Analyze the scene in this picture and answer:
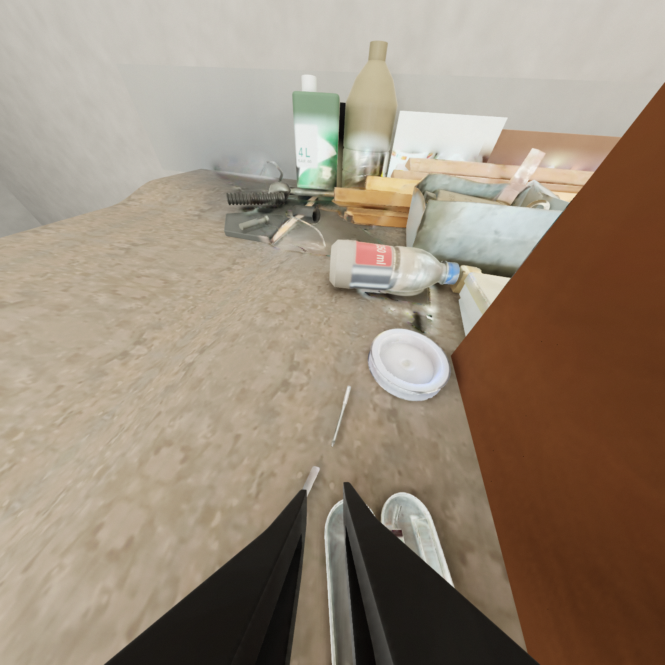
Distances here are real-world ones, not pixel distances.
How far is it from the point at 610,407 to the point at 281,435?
0.182 m

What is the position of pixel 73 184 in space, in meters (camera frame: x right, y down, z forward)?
(-1.350, -0.770, 1.056)

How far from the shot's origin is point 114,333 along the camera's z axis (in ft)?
0.889

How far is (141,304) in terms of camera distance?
12.30 inches

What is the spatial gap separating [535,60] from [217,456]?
99.3 cm

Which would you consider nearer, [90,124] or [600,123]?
[600,123]

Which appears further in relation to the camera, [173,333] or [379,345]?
[173,333]

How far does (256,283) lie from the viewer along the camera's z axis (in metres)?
0.340

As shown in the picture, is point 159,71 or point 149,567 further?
point 159,71

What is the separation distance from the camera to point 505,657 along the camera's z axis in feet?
0.086

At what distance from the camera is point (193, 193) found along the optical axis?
2.069 ft

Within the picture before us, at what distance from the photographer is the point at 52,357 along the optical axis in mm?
241

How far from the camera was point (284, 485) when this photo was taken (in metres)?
0.140

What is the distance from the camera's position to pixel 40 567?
0.115 metres

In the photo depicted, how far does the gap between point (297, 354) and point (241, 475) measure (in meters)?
0.111

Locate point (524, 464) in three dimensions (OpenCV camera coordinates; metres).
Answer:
(0.112, 0.077, 0.118)

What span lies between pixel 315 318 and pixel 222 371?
0.388ft
